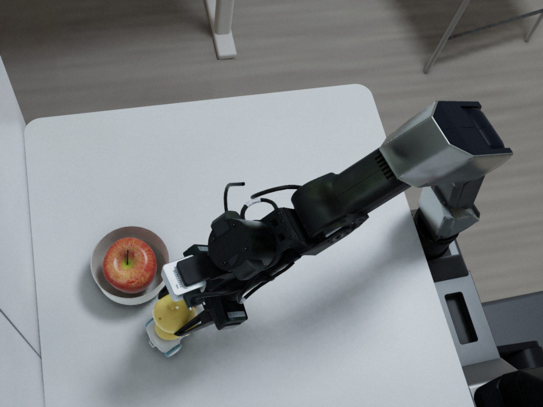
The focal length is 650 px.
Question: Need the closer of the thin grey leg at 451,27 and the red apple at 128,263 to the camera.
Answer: The red apple.

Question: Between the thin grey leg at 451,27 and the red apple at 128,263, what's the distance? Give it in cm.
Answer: 142.9 cm.

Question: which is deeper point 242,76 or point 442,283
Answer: Point 242,76.

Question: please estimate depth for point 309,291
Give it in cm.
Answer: 99.9 cm.

